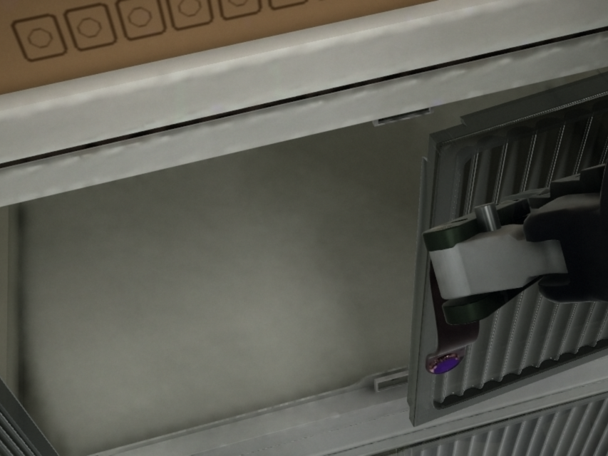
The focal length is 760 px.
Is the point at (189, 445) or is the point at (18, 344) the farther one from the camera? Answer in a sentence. Ranking the point at (189, 445) and the point at (18, 344) by depth, the farther comes out as the point at (18, 344).
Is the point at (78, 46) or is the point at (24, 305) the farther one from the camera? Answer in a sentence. Ranking the point at (78, 46) and the point at (24, 305) by depth, the farther comes out as the point at (24, 305).
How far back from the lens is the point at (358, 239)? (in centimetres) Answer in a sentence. From the viewpoint of this photo, the point at (358, 239) is 54.8 centimetres away.
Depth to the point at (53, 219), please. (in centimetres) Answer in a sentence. The camera sees the point at (53, 219) at a depth of 58.3 centimetres.
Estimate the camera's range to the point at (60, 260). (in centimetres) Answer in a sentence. The point at (60, 260) has a depth from the camera of 55.5 centimetres.
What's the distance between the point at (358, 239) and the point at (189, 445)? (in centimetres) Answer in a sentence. Taking depth into account, the point at (358, 239) and the point at (189, 445) are 20.3 centimetres apart.
